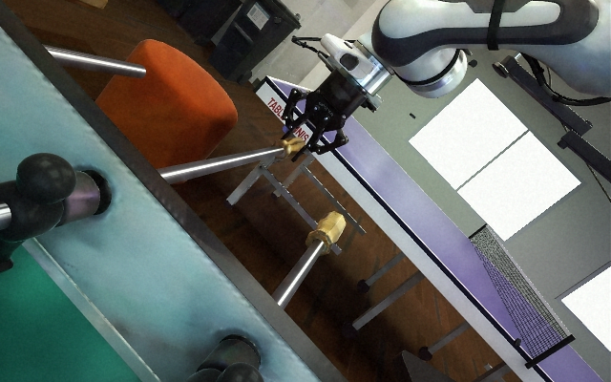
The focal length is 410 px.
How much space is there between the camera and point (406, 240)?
1.454m

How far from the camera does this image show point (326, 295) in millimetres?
2337

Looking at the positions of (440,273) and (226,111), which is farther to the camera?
(226,111)

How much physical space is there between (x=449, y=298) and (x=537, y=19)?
3.842ft

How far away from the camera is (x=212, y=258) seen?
0.266 m

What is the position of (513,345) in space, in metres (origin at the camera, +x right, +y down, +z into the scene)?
(0.717, 0.532, 1.405)

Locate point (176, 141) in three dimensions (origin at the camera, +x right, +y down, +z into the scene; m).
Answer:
(-0.555, -0.211, 1.746)

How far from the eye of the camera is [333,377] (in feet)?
0.894

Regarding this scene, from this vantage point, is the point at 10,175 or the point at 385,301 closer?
the point at 10,175

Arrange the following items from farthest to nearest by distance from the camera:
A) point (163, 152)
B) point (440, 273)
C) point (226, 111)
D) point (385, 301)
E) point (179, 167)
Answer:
point (385, 301) → point (226, 111) → point (163, 152) → point (440, 273) → point (179, 167)

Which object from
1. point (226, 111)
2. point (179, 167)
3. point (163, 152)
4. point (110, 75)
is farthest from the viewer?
point (110, 75)

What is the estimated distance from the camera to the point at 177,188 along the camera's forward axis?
1.973 m

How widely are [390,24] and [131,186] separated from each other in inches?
15.79

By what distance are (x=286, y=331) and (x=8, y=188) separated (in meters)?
0.181

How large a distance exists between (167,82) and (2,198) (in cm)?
154.2

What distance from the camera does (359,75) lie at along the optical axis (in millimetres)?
652

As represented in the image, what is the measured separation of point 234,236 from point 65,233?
1783mm

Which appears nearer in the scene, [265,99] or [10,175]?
[10,175]

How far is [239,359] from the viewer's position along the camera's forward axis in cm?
24.4

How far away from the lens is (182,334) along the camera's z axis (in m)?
0.280

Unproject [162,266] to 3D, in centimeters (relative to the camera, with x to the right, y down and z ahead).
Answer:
(-9.6, 5.1, 27.5)

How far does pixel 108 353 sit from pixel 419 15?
49.1cm

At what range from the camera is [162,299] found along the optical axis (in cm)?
27.9
